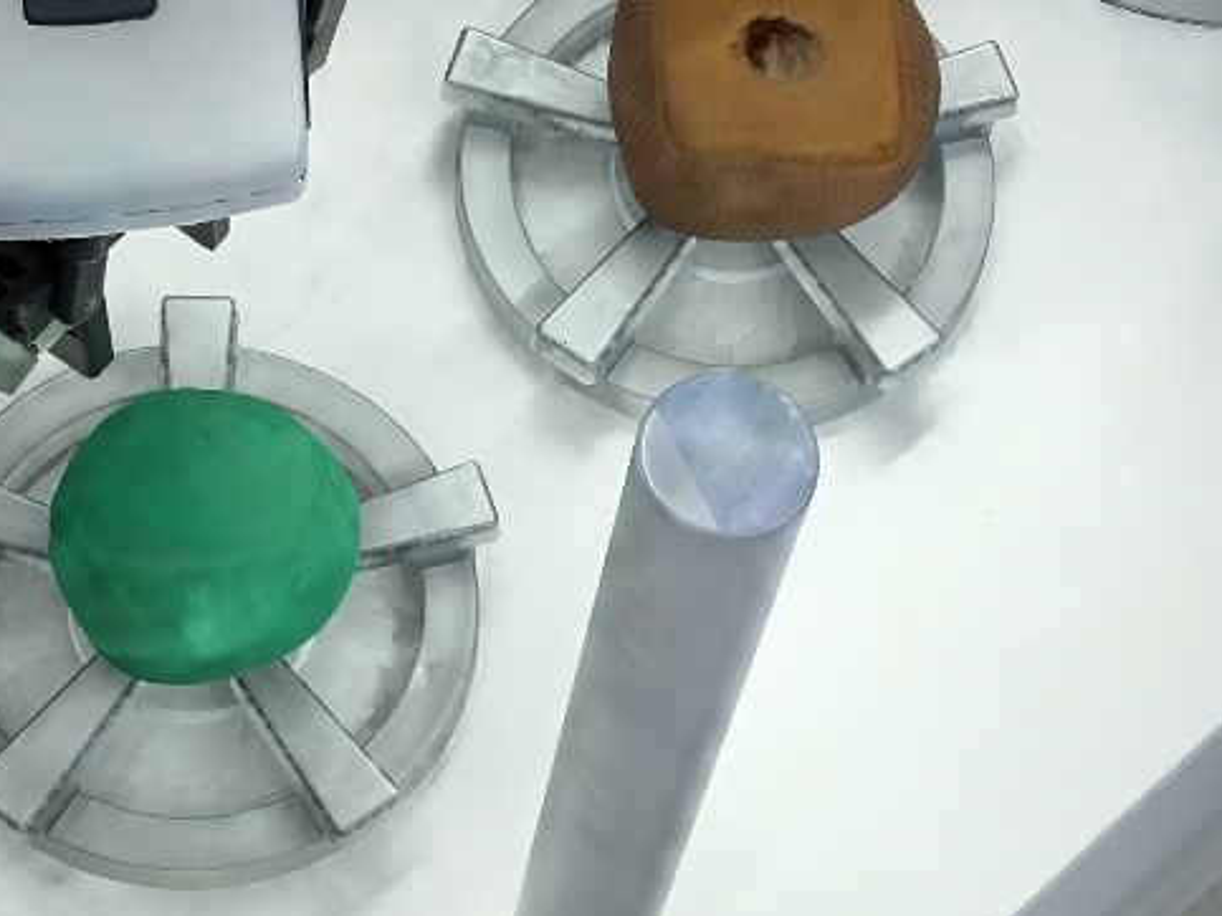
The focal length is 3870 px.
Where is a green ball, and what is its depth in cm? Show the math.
Position in the image: (206, 512)
Edges: (63, 607), (338, 457)
Apparent span = √((338 − 63)² + (607 − 457)²) = 313 px
Physical span ≈ 6.8 cm
Distance from the camera = focal length × physical span / apparent span = 3870 × 6.8 / 313 = 84.1 cm
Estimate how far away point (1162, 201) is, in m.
0.952
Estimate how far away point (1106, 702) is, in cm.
89.7
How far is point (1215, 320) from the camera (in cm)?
93.9
